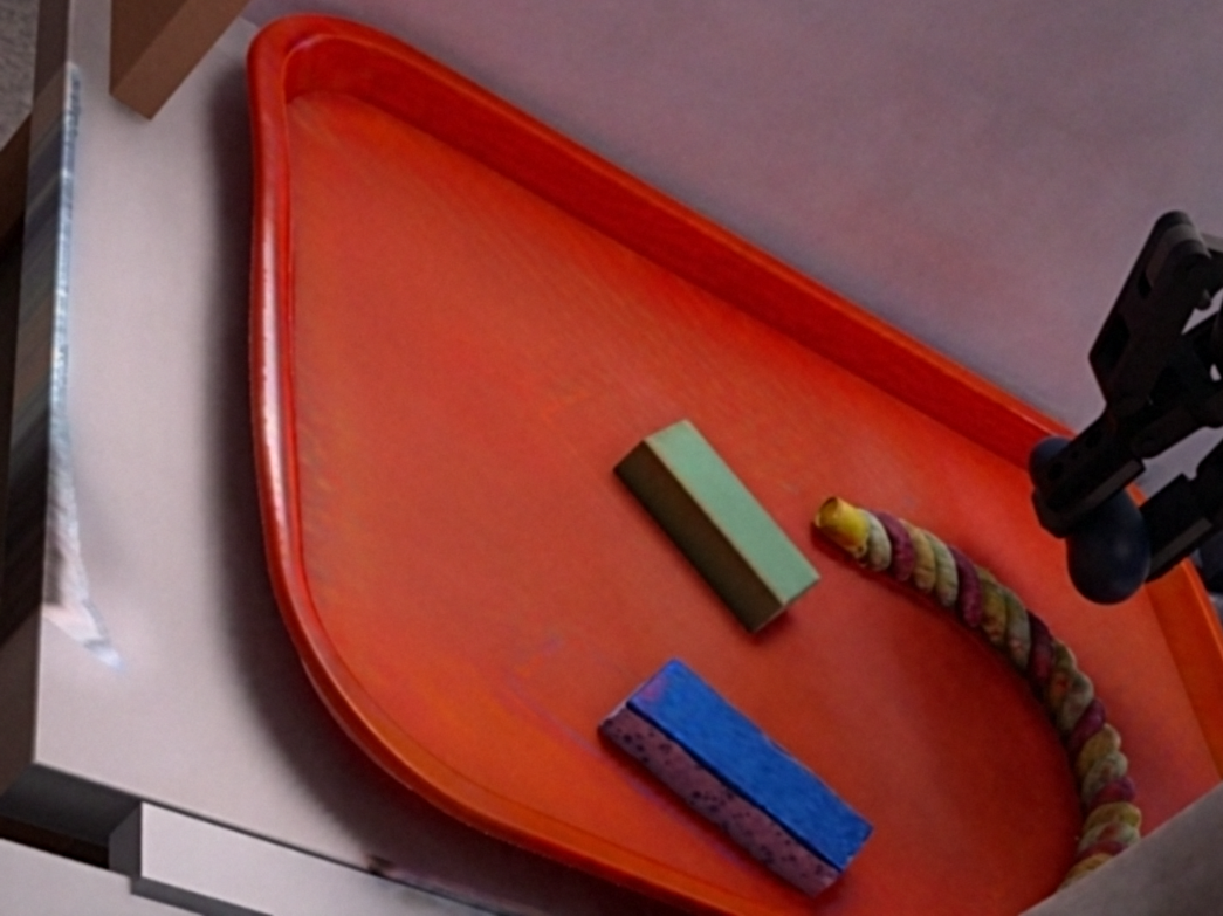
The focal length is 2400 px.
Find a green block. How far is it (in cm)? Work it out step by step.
Location: (735, 574)
Edges: (644, 438), (787, 608)
Size in the image = √((787 − 644)² + (608 − 438)²) = 222 px
Actual size ≈ 6.1 cm
Depth = focal length × actual size ÷ size in the image = 2400 × 6.1 ÷ 222 = 65.9 cm
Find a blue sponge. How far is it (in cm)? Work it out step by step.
Location: (755, 785)
Edges: (634, 690), (844, 868)
Size in the image = √((844 − 634)² + (868 − 690)²) = 275 px
Actual size ≈ 6.9 cm
Depth = focal length × actual size ÷ size in the image = 2400 × 6.9 ÷ 275 = 60.2 cm
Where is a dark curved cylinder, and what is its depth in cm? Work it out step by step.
Location: (1104, 544)
Edges: (1074, 586), (1146, 527)
Size in the image = √((1146 − 1074)² + (586 − 527)²) = 93 px
Actual size ≈ 3.1 cm
Depth = focal length × actual size ÷ size in the image = 2400 × 3.1 ÷ 93 = 80.0 cm
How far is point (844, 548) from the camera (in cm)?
73.0
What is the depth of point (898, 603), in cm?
73.7
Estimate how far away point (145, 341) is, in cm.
57.5
